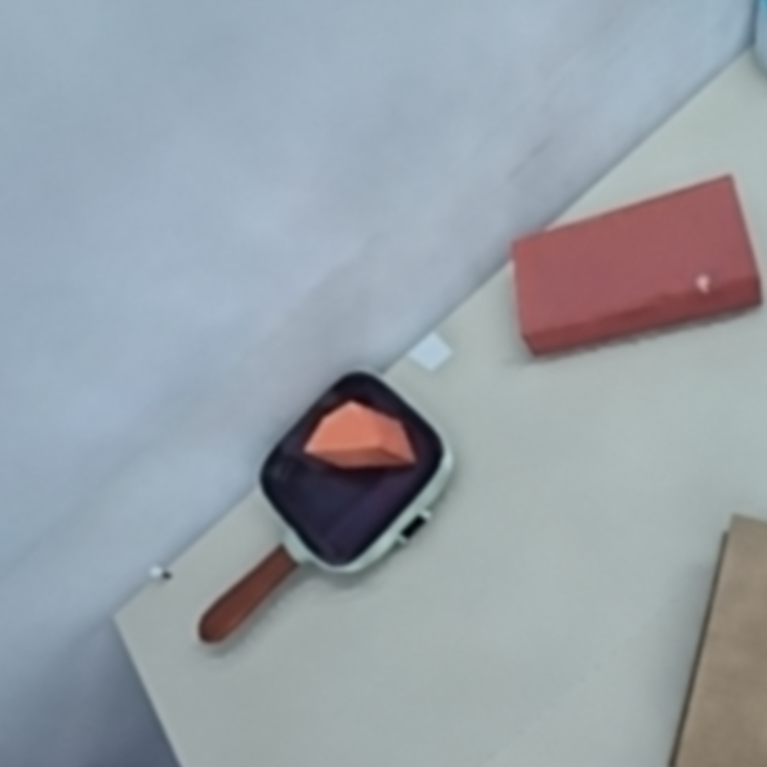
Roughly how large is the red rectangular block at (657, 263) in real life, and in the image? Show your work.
Actual span ≈ 23.0 cm
Endpoints: (516, 303), (749, 238)
Span in the image = √((749 - 516)² + (303 - 238)²) = 242 px
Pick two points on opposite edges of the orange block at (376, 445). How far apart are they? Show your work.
Actual span ≈ 10.4 cm
Endpoints: (320, 423), (415, 461)
Span in the image = √((415 - 320)² + (461 - 423)²) = 102 px
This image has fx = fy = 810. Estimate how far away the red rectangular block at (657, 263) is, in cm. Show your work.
Distance = focal length × actual span / span in the image = 810 × 23.0 / 242 = 77.0 cm
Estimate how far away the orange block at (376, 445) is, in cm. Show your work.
Distance = focal length × actual span / span in the image = 810 × 10.4 / 102 = 82.6 cm
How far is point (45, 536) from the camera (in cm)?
79.8
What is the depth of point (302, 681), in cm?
81.6
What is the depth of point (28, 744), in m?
1.02
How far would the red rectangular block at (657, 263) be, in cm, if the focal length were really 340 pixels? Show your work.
Distance = focal length × actual span / span in the image = 340 × 23.0 / 242 = 32.3 cm
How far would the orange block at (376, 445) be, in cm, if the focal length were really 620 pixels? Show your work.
Distance = focal length × actual span / span in the image = 620 × 10.4 / 102 = 63.2 cm
